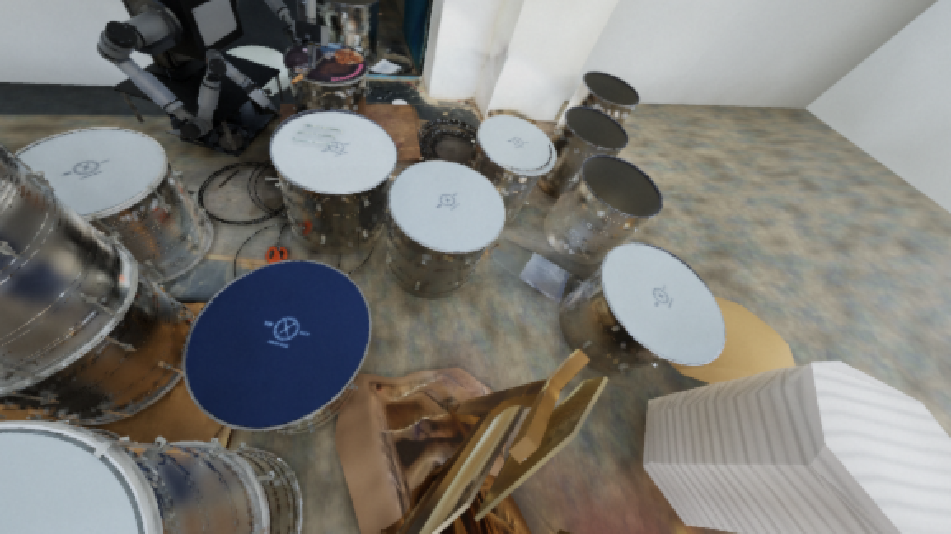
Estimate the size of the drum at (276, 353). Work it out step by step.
Real span ≈ 44.8 cm
Endpoints: (276, 262), (276, 431)
Span in pixels = 431 - 262 = 169 px
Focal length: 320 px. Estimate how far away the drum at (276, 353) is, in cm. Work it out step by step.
Depth = focal length * real span / span in pixels = 320 * 44.8 / 169 = 84.8 cm
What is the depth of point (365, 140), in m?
1.343
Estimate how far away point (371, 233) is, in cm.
153.1
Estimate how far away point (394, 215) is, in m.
1.165
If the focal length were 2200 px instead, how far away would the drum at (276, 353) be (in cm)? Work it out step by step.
Depth = focal length * real span / span in pixels = 2200 * 44.8 / 169 = 583.2 cm
